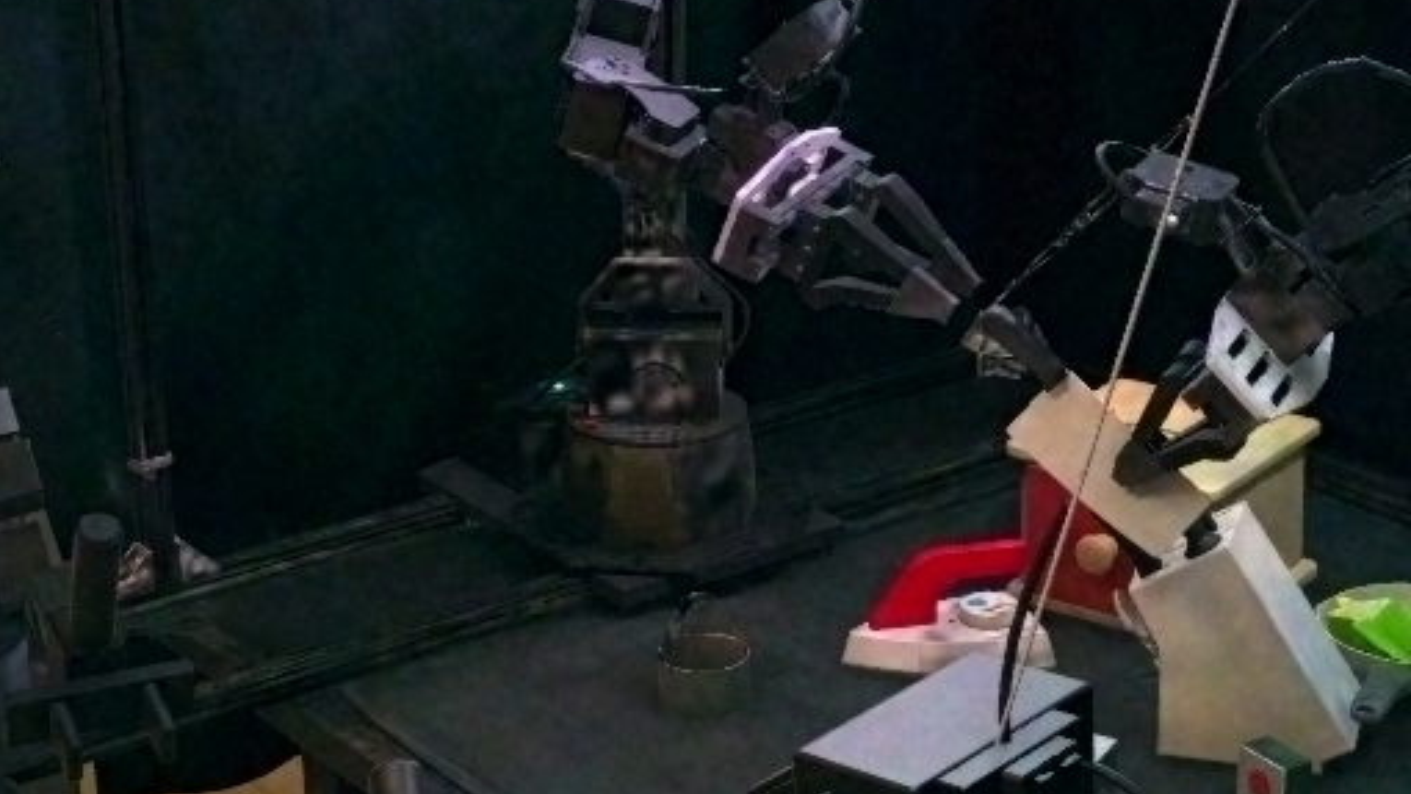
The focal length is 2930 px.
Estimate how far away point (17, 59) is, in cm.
184.3
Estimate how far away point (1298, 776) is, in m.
1.606
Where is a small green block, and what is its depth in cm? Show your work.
Pixel: (1265, 770)
Endpoints: (1237, 781), (1310, 781)
Size in the image = 1310 − 1237 = 73 px
Real size ≈ 4.2 cm
Depth = focal length × real size ÷ size in the image = 2930 × 4.2 ÷ 73 = 168.6 cm
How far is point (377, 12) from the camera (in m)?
2.028
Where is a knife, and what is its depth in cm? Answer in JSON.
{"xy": [1047, 427], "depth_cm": 154.4}
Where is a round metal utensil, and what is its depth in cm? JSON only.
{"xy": [715, 687], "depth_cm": 176.1}
